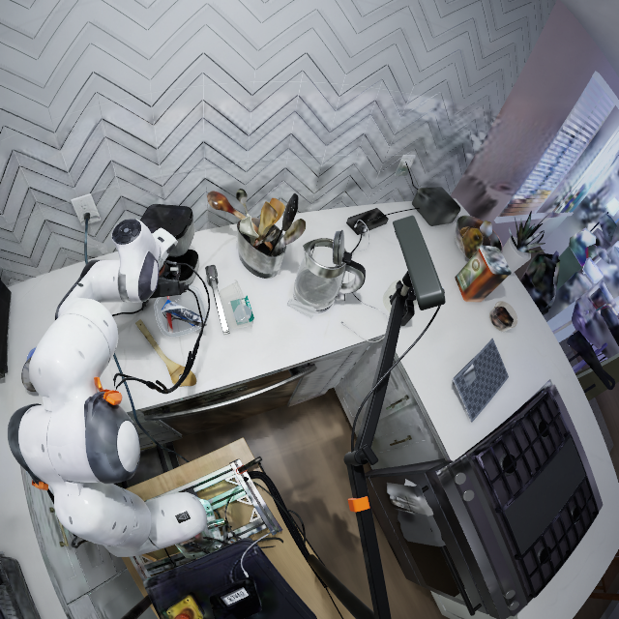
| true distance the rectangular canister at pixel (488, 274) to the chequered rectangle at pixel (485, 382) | 0.4m |
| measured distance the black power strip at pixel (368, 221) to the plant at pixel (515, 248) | 0.8m |
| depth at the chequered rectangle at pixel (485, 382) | 1.0m |
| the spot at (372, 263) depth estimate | 1.2m |
